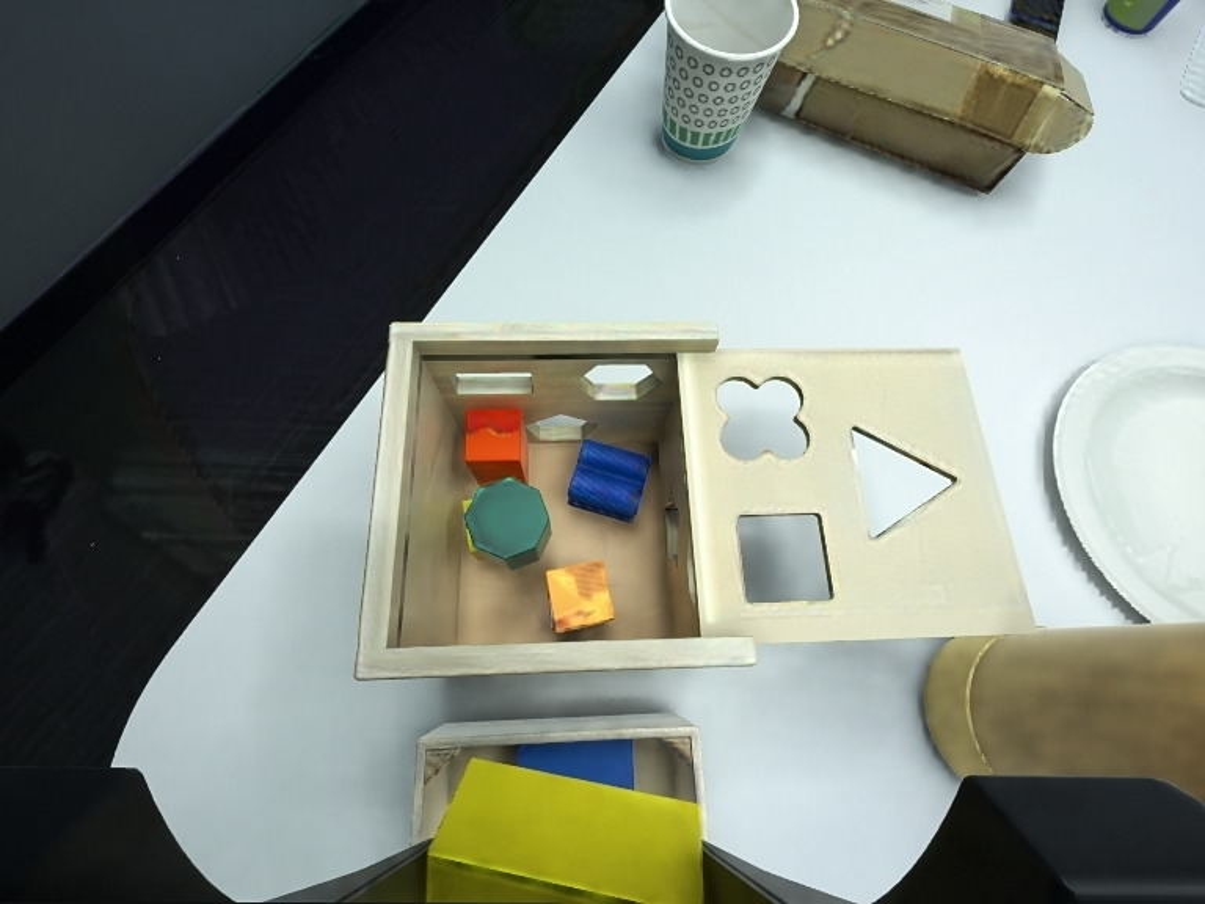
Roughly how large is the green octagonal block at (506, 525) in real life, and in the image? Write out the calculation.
True span ≈ 3.7 cm
Edges: (470, 537), (547, 512)
Apparent span = √((547 - 470)² + (537 - 512)²) = 81 px
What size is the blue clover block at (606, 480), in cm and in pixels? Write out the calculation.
True span ≈ 3.9 cm
Edges: (574, 471), (643, 490)
Apparent span = √((643 - 574)² + (490 - 471)²) = 72 px
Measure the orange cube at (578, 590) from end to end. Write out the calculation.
True span ≈ 2.9 cm
Edges: (573, 565), (586, 627)
Apparent span = √((586 - 573)² + (627 - 565)²) = 63 px
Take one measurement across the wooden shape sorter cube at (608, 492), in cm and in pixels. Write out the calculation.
True span ≈ 25.3 cm
Edges: (372, 501), (996, 478)
Apparent span = √((996 - 372)² + (501 - 478)²) = 624 px
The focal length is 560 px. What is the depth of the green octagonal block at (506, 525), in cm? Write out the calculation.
Distance = focal length × true span / apparent span = 560 × 3.7 / 81 = 25.6 cm
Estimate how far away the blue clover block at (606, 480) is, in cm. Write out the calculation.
Distance = focal length × true span / apparent span = 560 × 3.9 / 72 = 30.3 cm
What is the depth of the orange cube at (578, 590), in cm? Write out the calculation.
Distance = focal length × true span / apparent span = 560 × 2.9 / 63 = 25.8 cm
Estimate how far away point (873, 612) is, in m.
0.216
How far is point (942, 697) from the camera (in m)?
0.308
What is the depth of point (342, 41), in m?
1.431
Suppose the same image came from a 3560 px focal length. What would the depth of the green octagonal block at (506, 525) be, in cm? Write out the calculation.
Distance = focal length × true span / apparent span = 3560 × 3.7 / 81 = 162.6 cm
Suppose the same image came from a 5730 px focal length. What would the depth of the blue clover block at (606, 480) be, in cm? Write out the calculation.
Distance = focal length × true span / apparent span = 5730 × 3.9 / 72 = 310.4 cm
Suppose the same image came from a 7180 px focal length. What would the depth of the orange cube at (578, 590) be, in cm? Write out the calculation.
Distance = focal length × true span / apparent span = 7180 × 2.9 / 63 = 330.5 cm
